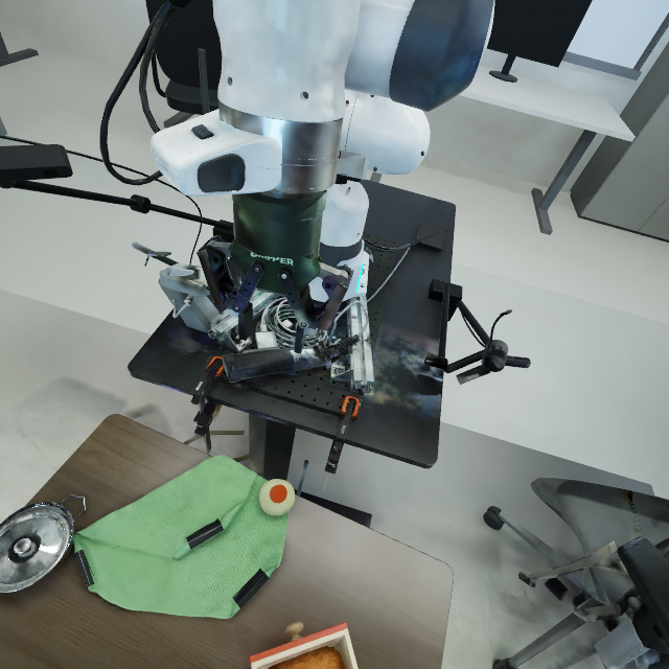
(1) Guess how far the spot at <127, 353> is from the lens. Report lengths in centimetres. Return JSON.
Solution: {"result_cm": 158.1}
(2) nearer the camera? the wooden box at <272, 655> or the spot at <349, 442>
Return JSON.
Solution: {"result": "wooden box at <272, 655>"}
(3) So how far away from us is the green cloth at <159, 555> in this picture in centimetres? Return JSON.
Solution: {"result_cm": 55.0}
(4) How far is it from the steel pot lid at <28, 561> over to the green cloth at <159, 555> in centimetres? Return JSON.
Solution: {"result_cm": 15.4}
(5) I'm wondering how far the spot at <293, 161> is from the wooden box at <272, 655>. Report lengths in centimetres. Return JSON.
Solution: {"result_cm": 50.3}
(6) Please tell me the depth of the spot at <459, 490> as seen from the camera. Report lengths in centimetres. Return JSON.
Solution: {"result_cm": 143.5}
